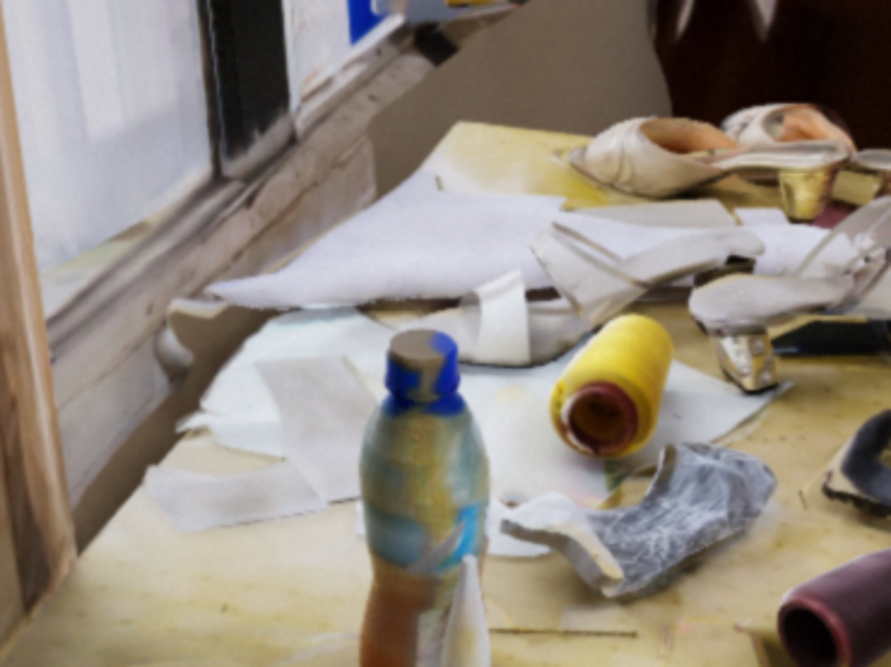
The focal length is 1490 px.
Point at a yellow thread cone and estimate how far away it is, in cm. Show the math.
Position in the image: (629, 359)
Endpoints: (580, 351), (654, 426)
Apparent size = √((654 - 580)² + (426 - 351)²) = 105 px
Actual size ≈ 6.9 cm
Distance from the camera = focal length × actual size / apparent size = 1490 × 6.9 / 105 = 97.9 cm
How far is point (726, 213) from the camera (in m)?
1.282
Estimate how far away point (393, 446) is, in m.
0.668
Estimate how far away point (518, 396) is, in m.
1.020
